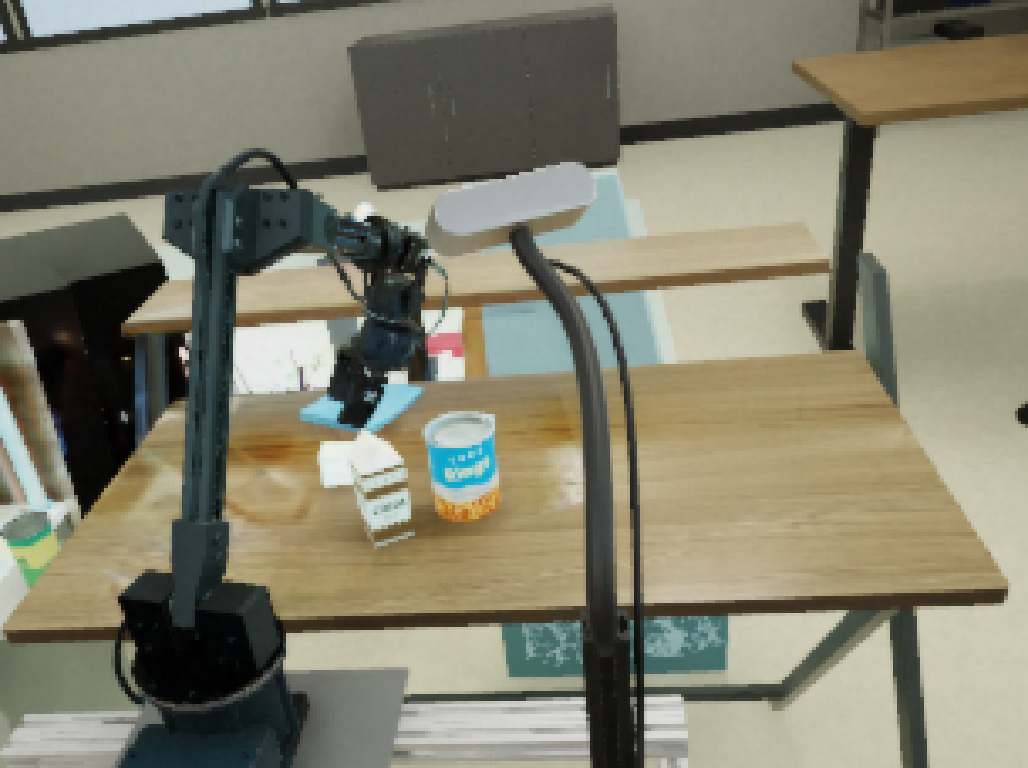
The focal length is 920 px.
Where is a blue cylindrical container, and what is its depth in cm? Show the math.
Location: (460, 446)
Edge pixels: (459, 411), (465, 521)
Size in pixels = sqrt((465 - 459)**2 + (521 - 411)**2) = 110 px
Physical size ~ 10.5 cm
Depth = focal length * physical size / size in pixels = 920 * 10.5 / 110 = 87.8 cm
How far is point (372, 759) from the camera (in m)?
0.624
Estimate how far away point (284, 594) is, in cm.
80.0
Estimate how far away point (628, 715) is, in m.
0.398
